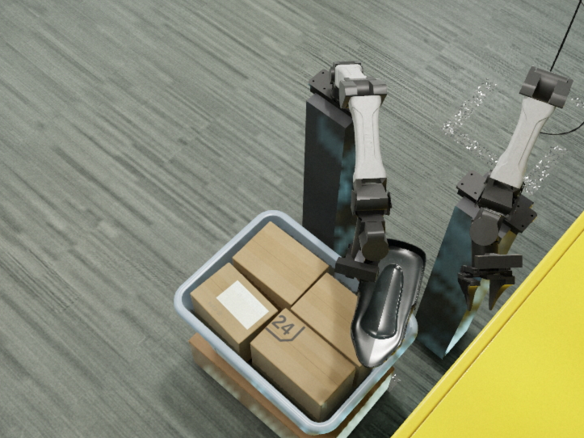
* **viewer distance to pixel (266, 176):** 2.95 m.
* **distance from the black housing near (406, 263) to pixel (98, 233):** 1.40 m.
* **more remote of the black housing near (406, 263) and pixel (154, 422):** Pixel (154, 422).
